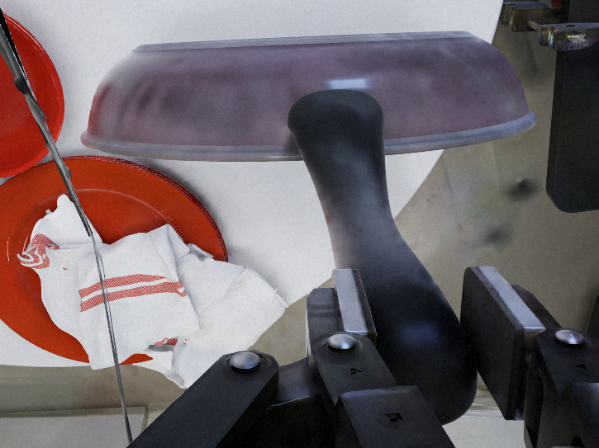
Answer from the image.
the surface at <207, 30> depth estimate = 0.587 m.
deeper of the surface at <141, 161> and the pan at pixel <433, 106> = The surface at <141, 161>.
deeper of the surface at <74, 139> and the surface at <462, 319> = The surface at <74, 139>.
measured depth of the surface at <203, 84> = 0.343 m.
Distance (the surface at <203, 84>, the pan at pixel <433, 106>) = 0.120 m.
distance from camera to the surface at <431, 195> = 1.544 m.
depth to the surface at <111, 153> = 0.373 m.
